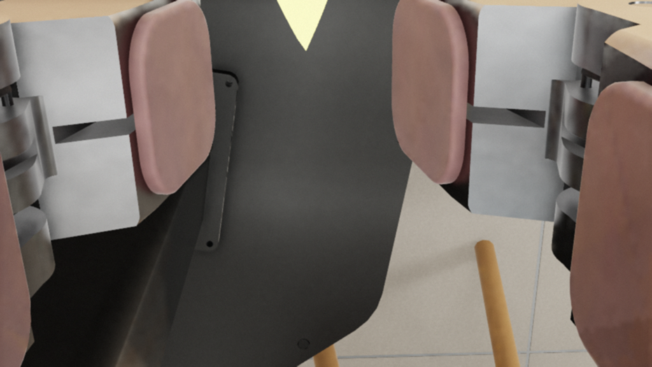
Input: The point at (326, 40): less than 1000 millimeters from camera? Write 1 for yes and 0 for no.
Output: 1
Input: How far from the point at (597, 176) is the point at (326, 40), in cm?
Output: 58 centimeters
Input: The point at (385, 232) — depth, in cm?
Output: 72 centimeters
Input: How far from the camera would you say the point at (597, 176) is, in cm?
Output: 7 centimeters
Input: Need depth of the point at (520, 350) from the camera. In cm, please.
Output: 108 centimeters
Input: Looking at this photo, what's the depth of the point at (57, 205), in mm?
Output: 109 millimeters
